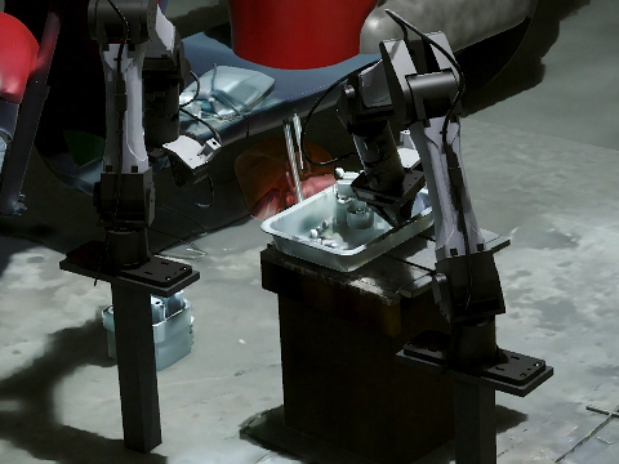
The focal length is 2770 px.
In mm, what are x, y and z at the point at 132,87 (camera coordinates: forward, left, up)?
(4117, 264, 216)

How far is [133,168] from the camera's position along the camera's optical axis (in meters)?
4.135

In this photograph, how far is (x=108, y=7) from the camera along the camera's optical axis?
410.1cm

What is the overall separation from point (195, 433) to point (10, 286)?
0.672m

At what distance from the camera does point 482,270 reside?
3808 mm

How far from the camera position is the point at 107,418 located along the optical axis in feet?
14.480

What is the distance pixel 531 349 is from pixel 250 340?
0.472 metres

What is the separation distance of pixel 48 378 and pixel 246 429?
0.391 metres

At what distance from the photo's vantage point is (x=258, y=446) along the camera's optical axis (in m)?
4.305

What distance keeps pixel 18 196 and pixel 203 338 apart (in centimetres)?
40.0

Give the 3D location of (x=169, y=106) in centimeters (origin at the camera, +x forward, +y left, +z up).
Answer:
(438.8, 22.2, 19.9)

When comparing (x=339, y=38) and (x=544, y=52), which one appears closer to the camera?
(x=339, y=38)

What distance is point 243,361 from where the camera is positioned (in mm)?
4575

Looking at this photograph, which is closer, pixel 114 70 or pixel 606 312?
pixel 114 70

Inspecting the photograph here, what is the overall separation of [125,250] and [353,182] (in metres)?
0.362

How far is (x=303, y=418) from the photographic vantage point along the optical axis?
14.189 feet

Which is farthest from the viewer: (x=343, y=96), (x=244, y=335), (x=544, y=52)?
(x=544, y=52)

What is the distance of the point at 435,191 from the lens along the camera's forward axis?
3.826 meters

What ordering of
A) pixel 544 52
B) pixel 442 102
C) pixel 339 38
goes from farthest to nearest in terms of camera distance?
pixel 544 52 > pixel 339 38 > pixel 442 102

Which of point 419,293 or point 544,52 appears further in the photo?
point 544,52

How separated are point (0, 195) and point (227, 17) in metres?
1.513

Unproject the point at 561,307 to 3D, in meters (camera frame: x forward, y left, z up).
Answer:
(4.707, -0.428, -0.128)

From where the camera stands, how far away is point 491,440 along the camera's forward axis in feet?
12.820
